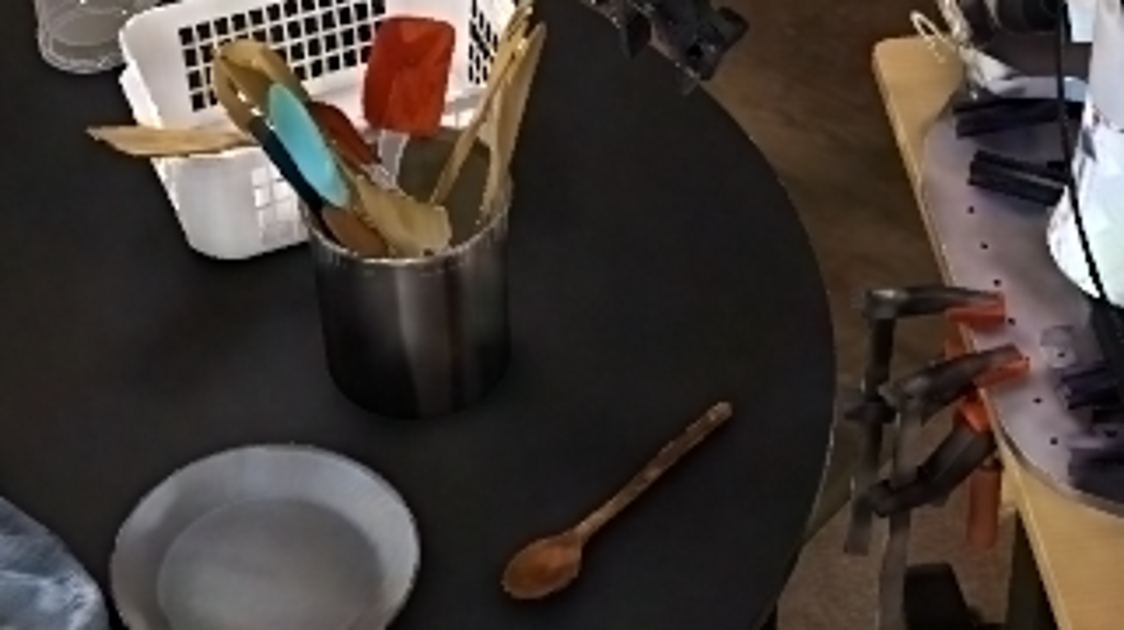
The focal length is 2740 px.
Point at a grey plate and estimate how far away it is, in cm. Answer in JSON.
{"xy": [208, 593], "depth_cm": 178.1}
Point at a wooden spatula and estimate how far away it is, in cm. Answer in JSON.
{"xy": [166, 141], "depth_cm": 194.6}
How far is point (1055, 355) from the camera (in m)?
1.919
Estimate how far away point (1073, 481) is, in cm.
183.0
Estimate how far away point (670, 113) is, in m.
2.145
